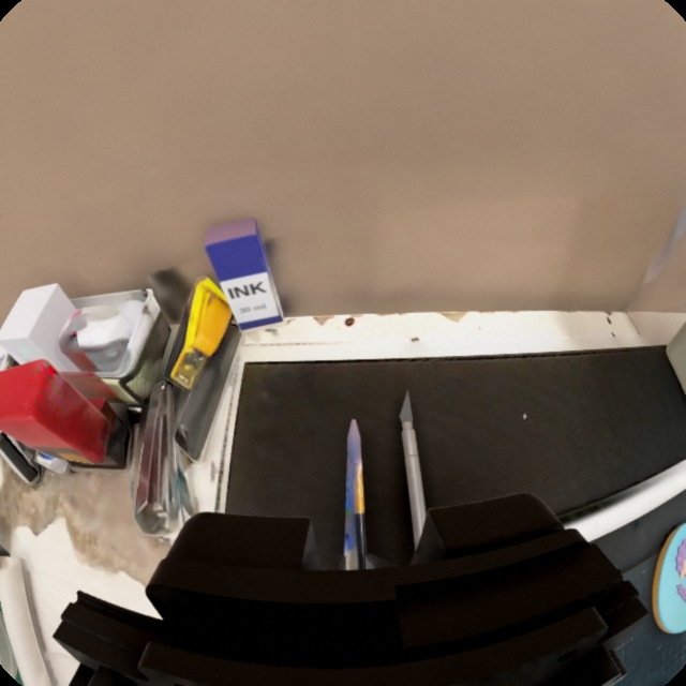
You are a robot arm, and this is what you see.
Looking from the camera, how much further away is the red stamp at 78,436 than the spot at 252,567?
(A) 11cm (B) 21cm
(A)
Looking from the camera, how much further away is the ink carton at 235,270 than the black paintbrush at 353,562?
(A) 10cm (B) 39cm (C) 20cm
(A)
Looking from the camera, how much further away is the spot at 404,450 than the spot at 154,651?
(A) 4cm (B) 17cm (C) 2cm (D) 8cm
(B)
